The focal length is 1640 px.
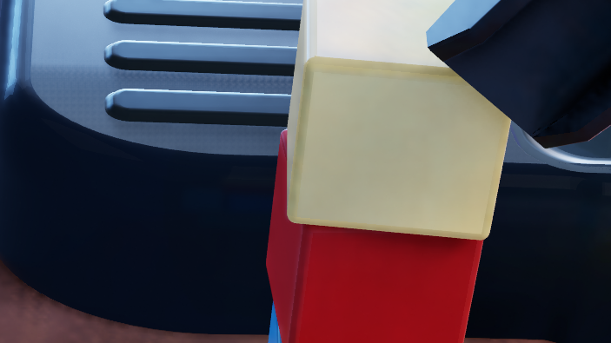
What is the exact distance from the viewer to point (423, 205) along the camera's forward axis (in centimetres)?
24.9

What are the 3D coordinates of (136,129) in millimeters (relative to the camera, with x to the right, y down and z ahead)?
(-37, -9, 360)

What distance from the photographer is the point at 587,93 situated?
0.707ft

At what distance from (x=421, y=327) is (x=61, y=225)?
121mm

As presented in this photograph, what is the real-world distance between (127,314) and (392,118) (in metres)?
0.143

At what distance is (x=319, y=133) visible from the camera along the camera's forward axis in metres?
0.243

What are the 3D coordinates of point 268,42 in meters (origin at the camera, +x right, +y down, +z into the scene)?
(-0.009, -0.032, 0.402)

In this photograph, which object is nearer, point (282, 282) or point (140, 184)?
point (282, 282)

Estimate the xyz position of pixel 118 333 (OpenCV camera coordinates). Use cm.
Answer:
(-4.2, 3.6, 36.7)

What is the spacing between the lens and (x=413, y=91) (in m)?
0.239

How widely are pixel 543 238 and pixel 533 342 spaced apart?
0.029 m

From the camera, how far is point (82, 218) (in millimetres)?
358

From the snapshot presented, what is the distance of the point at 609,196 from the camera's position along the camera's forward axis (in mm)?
363

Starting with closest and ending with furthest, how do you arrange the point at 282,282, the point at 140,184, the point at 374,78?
the point at 374,78 → the point at 282,282 → the point at 140,184

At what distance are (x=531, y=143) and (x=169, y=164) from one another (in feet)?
0.273

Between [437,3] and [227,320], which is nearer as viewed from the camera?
[437,3]

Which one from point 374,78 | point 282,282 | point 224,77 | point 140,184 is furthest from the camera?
point 224,77

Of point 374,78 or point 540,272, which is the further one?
point 540,272

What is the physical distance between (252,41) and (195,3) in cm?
2.1

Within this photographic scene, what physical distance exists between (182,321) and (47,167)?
0.046m

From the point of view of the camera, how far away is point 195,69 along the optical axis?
385 millimetres

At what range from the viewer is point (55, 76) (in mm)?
376

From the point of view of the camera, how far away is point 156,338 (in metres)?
0.368
